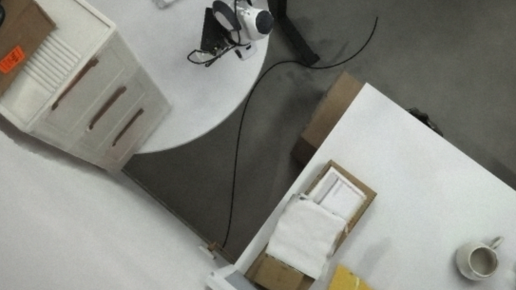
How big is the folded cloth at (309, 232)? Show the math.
Real size ≈ 20.1 cm
Edge pixels: (292, 267), (323, 207)
Size in the image = √((323 − 292)² + (267 − 207)²) = 68 px
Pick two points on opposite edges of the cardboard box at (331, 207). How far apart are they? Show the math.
Real size ≈ 18.2 cm
Edge pixels: (307, 189), (355, 225)
Size in the image = √((355 − 307)² + (225 − 189)²) = 60 px
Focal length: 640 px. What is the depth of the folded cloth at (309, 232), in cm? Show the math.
Distance = focal length × real size ÷ size in the image = 640 × 20.1 ÷ 68 = 189.2 cm
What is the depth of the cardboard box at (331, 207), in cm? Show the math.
Distance = focal length × real size ÷ size in the image = 640 × 18.2 ÷ 60 = 194.1 cm
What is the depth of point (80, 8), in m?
1.404
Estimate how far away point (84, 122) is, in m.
1.569
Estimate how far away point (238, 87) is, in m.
2.183
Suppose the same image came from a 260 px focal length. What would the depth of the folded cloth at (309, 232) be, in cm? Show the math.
Distance = focal length × real size ÷ size in the image = 260 × 20.1 ÷ 68 = 76.9 cm
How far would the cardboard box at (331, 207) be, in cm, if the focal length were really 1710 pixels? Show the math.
Distance = focal length × real size ÷ size in the image = 1710 × 18.2 ÷ 60 = 518.7 cm
